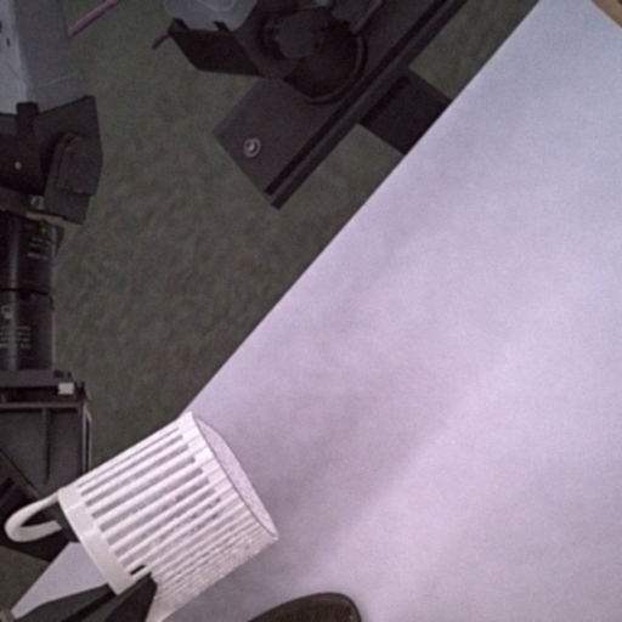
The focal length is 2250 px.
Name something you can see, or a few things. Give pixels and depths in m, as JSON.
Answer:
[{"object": "white plastic basket", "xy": [129, 471], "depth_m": 1.331}]

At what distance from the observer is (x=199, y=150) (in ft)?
8.715

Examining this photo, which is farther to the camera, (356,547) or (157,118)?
(157,118)

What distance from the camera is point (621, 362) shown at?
1.508m

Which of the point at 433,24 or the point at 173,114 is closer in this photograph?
the point at 433,24

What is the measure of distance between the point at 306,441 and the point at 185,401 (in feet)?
3.021

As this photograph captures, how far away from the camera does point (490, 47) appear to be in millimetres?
2461

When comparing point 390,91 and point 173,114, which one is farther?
point 173,114

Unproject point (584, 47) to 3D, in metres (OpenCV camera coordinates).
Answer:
(0.195, -0.188, 1.601)

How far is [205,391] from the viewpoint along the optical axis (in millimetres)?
1706

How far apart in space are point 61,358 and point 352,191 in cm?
42.9

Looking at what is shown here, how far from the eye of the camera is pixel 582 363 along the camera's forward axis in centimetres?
152.6

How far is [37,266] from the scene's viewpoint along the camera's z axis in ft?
4.796

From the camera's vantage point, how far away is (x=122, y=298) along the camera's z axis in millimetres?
2652

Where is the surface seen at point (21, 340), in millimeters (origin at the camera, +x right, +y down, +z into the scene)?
(-186, 19, 1444)

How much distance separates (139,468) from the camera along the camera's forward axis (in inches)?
52.38

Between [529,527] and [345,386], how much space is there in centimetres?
19.6

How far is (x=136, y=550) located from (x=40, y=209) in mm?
254
